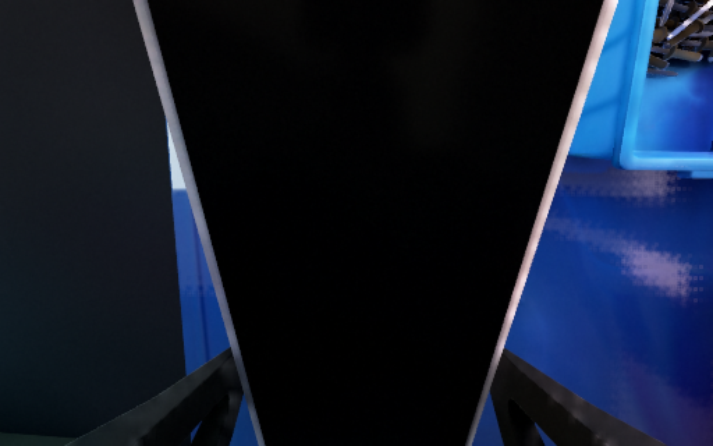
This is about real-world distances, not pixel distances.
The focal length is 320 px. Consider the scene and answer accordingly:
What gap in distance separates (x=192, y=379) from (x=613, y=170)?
228mm

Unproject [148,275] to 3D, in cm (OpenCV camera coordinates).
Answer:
(-64.1, 16.1, 100.0)

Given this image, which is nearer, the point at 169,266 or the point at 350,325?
the point at 350,325

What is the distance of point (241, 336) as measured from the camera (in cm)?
8.9

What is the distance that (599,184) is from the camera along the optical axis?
0.189 meters

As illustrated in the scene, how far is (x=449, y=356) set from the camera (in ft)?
0.303

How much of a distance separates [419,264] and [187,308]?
0.621 feet

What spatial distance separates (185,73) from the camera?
0.057 m

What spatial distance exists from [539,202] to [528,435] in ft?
0.209

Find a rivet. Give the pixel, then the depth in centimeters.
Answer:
(695, 57), 16.6 centimeters

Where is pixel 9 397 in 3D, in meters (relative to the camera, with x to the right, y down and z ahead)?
(-1.176, 0.591, 1.099)

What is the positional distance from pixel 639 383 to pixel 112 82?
1.201 m

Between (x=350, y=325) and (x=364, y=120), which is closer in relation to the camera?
(x=364, y=120)

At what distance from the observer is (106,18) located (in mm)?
864

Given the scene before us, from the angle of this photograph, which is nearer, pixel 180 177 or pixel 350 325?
pixel 350 325

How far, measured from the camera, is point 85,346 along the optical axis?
3.456 ft

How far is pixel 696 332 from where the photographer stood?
8.06 inches

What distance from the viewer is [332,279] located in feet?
0.259
